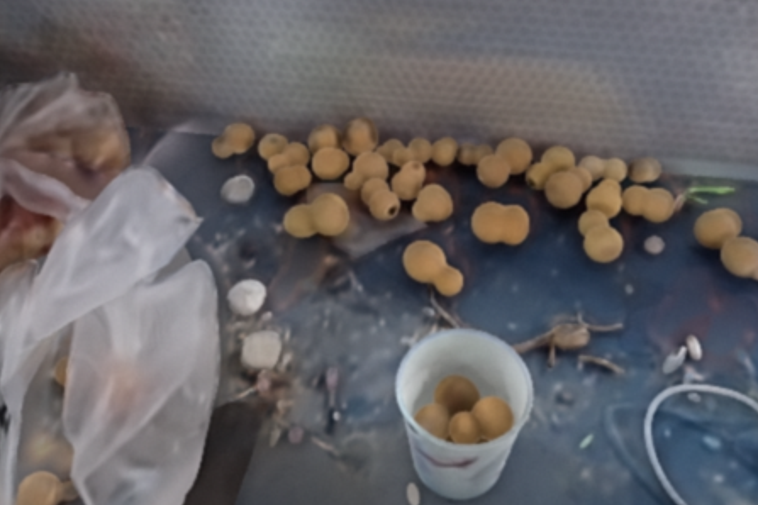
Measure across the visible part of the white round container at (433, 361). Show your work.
Real span ≈ 9.1 cm
Edges: (448, 329), (490, 487)
Span in pixels = √((490 − 448)² + (487 − 329)²) = 163 px
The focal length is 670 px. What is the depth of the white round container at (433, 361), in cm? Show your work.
Distance = focal length × real span ÷ span in pixels = 670 × 9.1 ÷ 163 = 37.4 cm
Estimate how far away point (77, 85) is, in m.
0.601
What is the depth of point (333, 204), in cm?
51.6
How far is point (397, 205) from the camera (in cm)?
53.7
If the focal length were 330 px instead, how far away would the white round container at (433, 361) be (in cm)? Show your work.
Distance = focal length × real span ÷ span in pixels = 330 × 9.1 ÷ 163 = 18.4 cm
